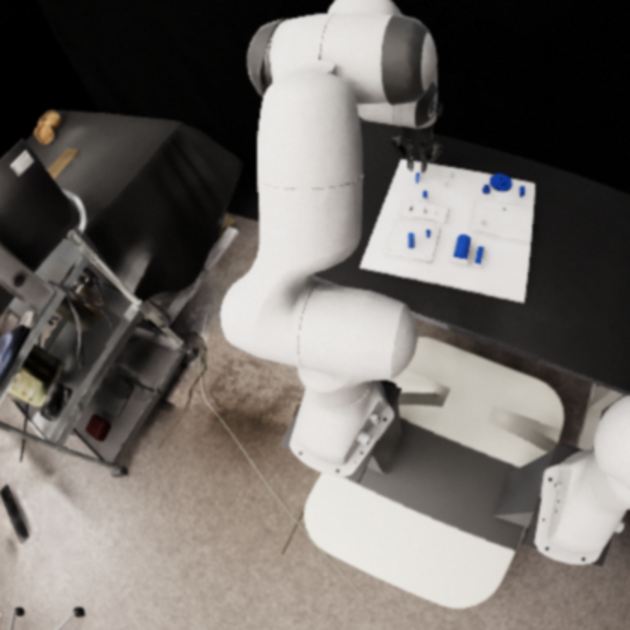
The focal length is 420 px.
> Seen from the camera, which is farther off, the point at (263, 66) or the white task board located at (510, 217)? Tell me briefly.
It's the white task board located at (510, 217).
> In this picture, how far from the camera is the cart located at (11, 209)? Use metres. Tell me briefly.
0.93 m or so.
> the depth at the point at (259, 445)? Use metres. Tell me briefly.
Maybe 1.64 m.
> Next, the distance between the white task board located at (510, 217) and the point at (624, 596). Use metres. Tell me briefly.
They're about 1.48 m apart.
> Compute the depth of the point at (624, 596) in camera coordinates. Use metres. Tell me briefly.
1.01 m, roughly.
